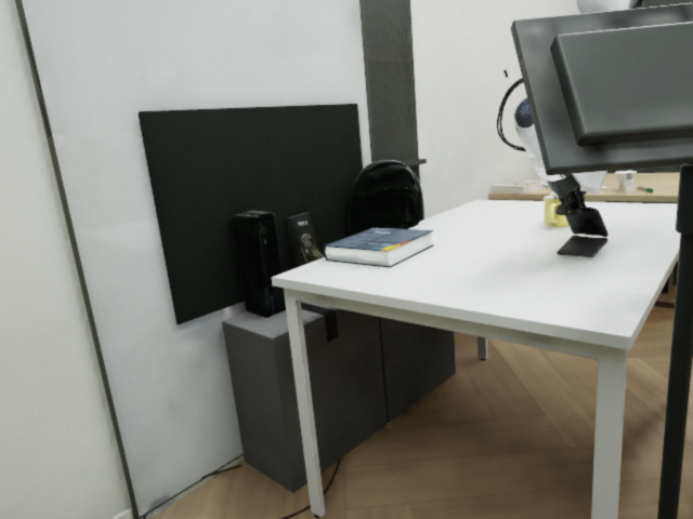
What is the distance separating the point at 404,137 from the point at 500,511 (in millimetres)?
1463

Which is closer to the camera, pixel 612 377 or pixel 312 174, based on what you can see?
pixel 612 377

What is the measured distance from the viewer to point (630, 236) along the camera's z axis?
1.348 metres

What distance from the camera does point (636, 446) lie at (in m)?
1.620

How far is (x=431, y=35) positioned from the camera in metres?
2.266

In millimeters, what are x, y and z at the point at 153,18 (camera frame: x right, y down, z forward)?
(-516, -643, 1350)

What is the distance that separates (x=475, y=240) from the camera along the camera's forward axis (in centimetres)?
145.1

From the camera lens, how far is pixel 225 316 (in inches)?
63.67

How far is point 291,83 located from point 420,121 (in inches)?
30.28

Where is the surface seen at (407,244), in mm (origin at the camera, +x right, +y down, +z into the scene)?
(160, -38, 1319)

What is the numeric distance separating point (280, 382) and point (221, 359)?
0.268m

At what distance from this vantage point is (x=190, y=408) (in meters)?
1.559

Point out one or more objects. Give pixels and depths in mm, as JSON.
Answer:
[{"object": "black case", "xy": [253, 264], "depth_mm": 1547}, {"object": "dark blue book", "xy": [378, 239], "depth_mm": 1369}]

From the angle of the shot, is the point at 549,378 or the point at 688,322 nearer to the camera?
the point at 688,322

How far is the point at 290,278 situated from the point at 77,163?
1.975 feet

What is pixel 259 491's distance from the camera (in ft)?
5.166

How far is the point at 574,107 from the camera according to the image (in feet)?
1.867

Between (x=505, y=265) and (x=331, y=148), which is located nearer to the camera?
(x=505, y=265)
